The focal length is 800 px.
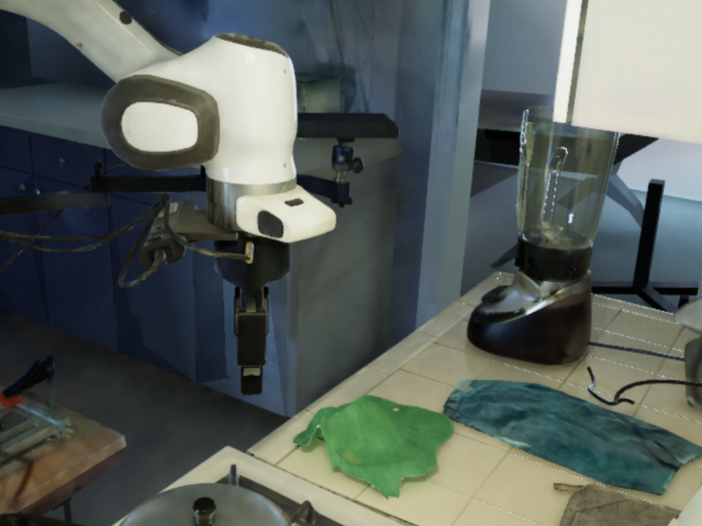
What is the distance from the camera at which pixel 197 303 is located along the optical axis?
8.661 ft

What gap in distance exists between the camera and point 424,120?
268.0cm

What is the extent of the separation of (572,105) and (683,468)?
1.810 feet

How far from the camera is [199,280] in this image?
260.4 cm

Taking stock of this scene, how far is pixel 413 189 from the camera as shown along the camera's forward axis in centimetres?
277.7

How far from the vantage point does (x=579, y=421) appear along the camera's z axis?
3.472ft

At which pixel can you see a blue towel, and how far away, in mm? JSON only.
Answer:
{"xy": [514, 412], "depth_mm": 1066}

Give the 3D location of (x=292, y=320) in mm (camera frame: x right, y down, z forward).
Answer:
(-177, 174, 2454)

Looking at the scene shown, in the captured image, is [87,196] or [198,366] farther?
[198,366]

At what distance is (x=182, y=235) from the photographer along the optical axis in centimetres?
74.8

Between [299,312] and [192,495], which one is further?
[299,312]

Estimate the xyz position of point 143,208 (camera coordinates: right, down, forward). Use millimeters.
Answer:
(-679, -180, 2648)

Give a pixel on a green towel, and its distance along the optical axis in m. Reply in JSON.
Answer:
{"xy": [410, 440], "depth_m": 0.997}

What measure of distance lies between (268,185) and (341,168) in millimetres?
549

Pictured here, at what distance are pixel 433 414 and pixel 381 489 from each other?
185mm

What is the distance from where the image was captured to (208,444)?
2.601 metres

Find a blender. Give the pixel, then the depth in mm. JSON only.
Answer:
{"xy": [537, 308], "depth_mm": 1203}

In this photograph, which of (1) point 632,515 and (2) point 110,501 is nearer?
(1) point 632,515

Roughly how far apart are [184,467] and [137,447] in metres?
0.191

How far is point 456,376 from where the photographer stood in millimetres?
1191
